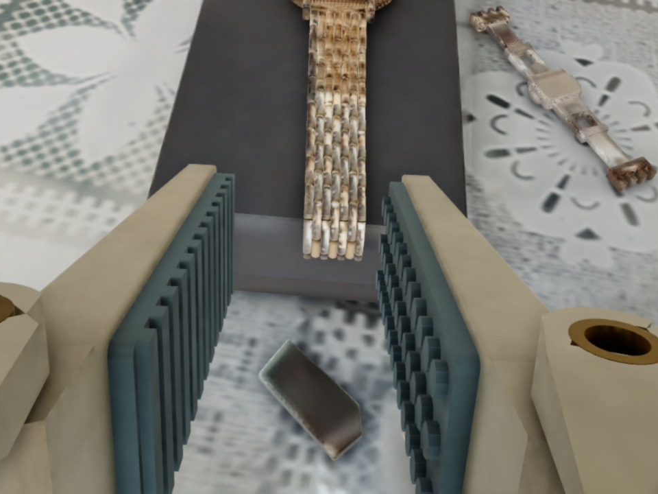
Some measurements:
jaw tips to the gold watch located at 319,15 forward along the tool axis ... 7.6 cm
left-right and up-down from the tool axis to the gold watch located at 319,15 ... right: 0.2 cm, up: 3.1 cm
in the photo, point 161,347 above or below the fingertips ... below
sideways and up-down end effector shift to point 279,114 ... left: 0.7 cm, up: 1.0 cm
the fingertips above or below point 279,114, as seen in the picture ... below
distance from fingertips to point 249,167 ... 4.3 cm
